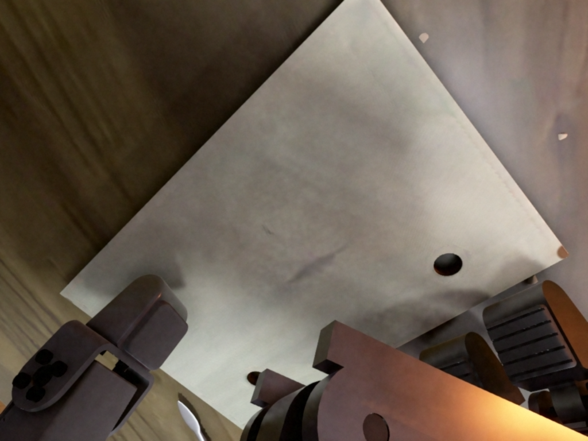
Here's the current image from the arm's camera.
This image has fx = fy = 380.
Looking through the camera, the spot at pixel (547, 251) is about 12 cm away.
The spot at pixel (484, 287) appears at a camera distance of 13 cm.
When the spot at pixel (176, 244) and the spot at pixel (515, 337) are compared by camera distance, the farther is the spot at pixel (176, 244).
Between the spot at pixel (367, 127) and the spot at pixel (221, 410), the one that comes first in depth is the spot at pixel (367, 127).
